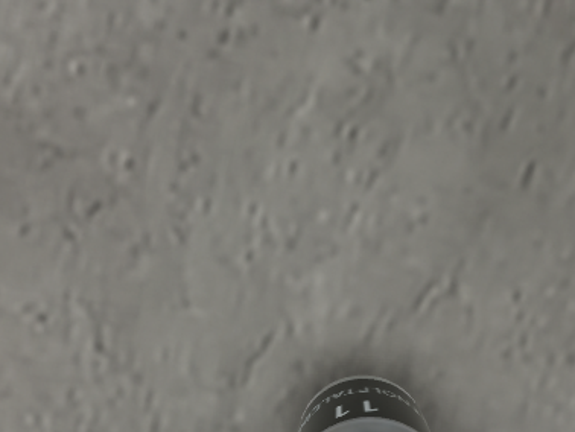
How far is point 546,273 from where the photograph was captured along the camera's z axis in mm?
103

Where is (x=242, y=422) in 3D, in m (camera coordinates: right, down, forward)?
(-0.008, 0.038, 0.109)

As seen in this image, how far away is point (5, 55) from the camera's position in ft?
0.380

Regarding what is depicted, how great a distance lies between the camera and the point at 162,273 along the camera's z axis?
11.2cm

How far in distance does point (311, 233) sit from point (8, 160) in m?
0.054

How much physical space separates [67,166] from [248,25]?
4.0cm

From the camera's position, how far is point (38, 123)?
11.5cm

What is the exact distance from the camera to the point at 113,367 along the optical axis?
113 mm

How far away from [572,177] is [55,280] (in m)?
0.093

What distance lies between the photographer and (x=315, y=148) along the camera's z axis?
0.109 metres

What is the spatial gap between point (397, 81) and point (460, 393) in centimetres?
5.6

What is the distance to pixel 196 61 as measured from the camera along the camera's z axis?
112mm

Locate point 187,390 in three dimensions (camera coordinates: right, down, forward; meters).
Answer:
(-0.018, 0.032, 0.111)

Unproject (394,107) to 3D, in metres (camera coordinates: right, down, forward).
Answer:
(0.019, -0.018, 0.107)

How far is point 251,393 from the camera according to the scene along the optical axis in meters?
0.109

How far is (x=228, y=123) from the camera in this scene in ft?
0.364

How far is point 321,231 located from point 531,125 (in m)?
0.041
